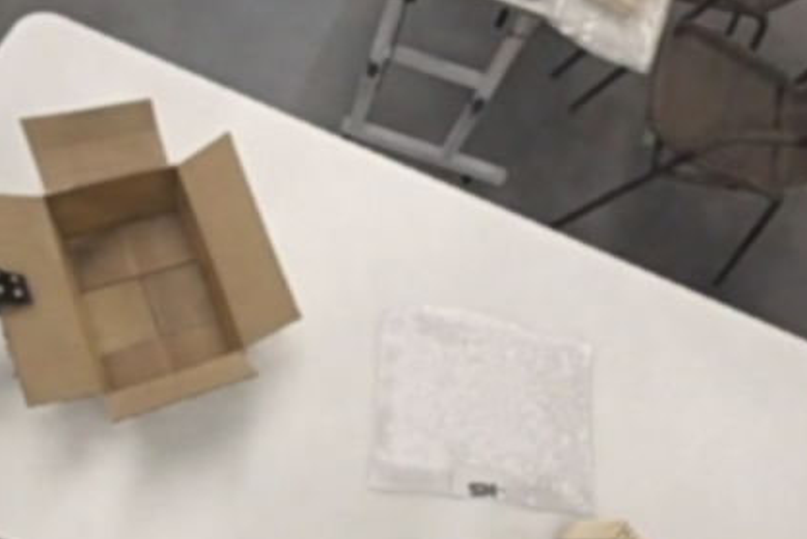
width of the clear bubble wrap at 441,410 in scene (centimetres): 26
